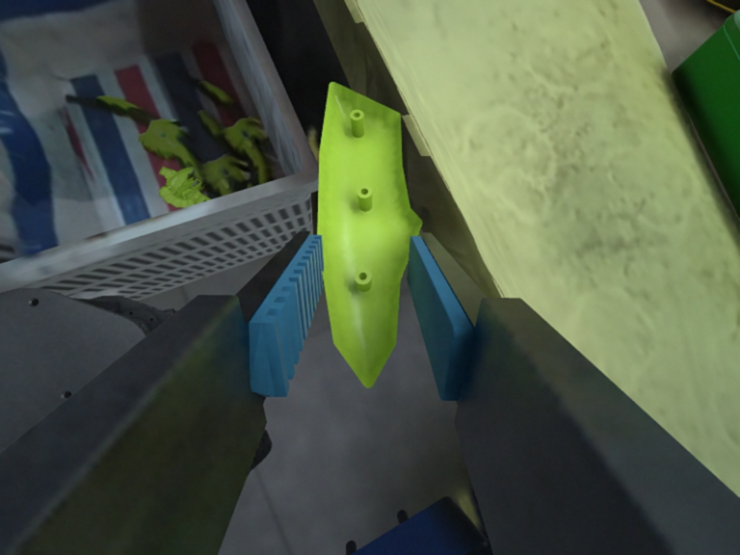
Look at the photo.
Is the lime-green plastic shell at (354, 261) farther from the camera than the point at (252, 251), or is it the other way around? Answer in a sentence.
For the lime-green plastic shell at (354, 261) versus the point at (252, 251), the deeper object is the point at (252, 251).
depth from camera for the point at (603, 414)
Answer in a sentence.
From the lens, the point at (603, 414) is about 0.021 meters away.
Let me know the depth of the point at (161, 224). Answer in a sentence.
In camera coordinates, the point at (161, 224) has a depth of 0.401 meters.
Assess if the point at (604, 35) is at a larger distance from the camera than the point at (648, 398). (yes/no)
Yes.
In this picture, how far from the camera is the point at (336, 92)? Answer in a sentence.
The estimated depth of the point at (336, 92) from the camera is 0.114 meters.
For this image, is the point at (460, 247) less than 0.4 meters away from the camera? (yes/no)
Yes.
